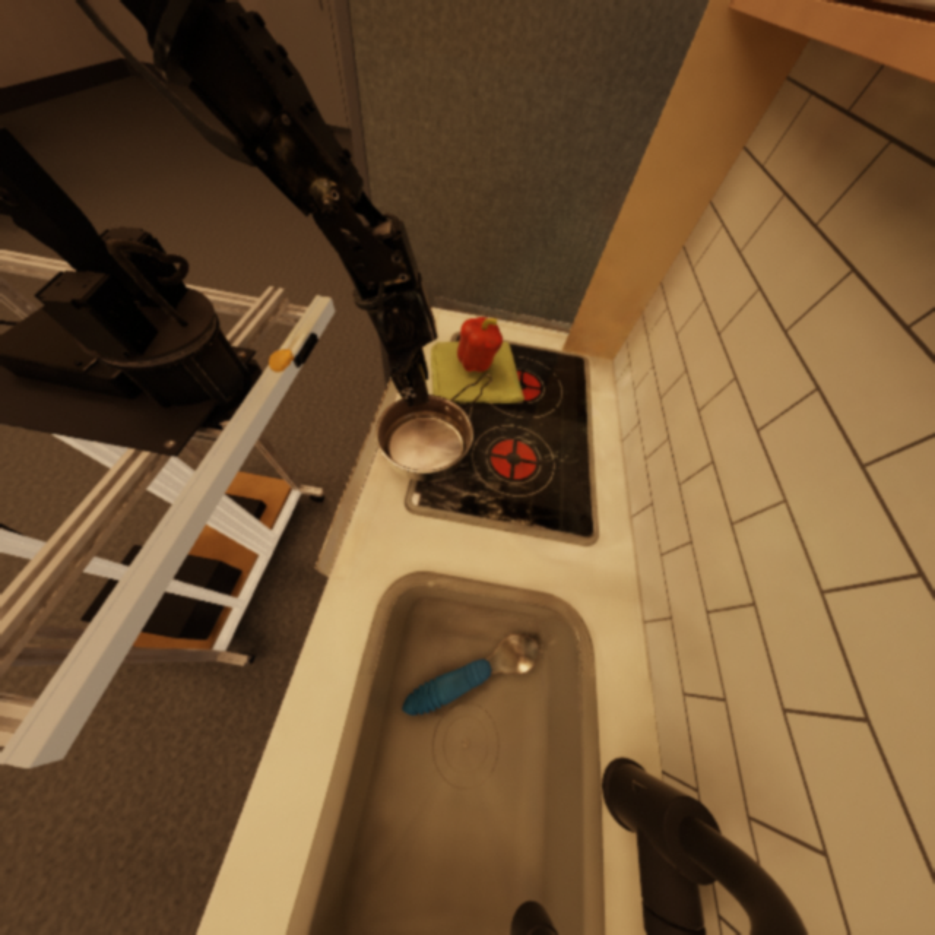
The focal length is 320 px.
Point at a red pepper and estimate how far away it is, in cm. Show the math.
Pixel: (478, 333)
Edges: (476, 370), (483, 317)
Apparent size = √((483 − 476)² + (370 − 317)²) = 53 px
Physical size ≈ 6.0 cm
Depth = focal length × physical size / apparent size = 320 × 6.0 / 53 = 36.2 cm
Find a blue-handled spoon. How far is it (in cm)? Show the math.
Pixel: (512, 659)
Edges: (409, 714), (537, 643)
Apparent size = √((537 − 409)² + (714 − 643)²) = 146 px
Physical size ≈ 13.1 cm
Depth = focal length × physical size / apparent size = 320 × 13.1 / 146 = 28.7 cm
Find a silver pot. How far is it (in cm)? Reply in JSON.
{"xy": [434, 425], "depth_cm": 35.9}
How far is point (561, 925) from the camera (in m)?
0.20
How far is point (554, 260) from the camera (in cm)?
53.2
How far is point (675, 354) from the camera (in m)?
0.31
